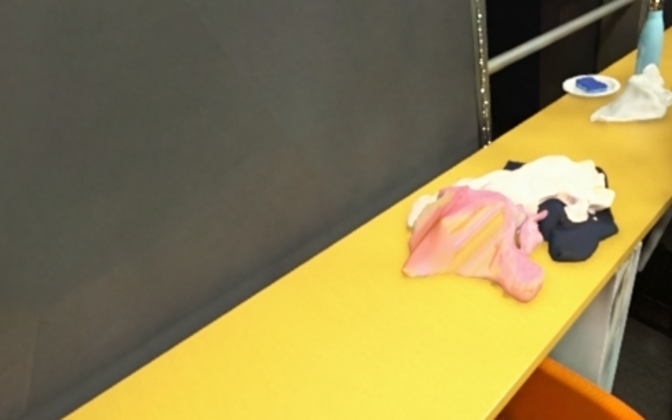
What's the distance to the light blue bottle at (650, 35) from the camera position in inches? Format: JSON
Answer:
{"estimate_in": 40.1}
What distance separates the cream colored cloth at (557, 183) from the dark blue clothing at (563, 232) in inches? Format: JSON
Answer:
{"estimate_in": 3.8}
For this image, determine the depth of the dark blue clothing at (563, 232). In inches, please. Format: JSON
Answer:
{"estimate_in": 28.0}
